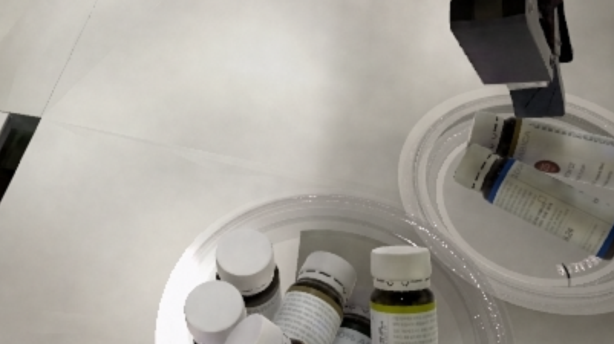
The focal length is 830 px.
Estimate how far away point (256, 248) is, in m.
0.304
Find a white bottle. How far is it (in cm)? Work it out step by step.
Pixel: (571, 161)
Opposite edges: (564, 177), (575, 130)
Apparent span = sqrt((575 - 564)^2 + (177 - 130)^2) = 48 px
Real span ≈ 2.3 cm
Depth = focal length * real span / apparent span = 830 * 2.3 / 48 = 39.8 cm
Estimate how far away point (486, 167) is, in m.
0.394
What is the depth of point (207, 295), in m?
0.293
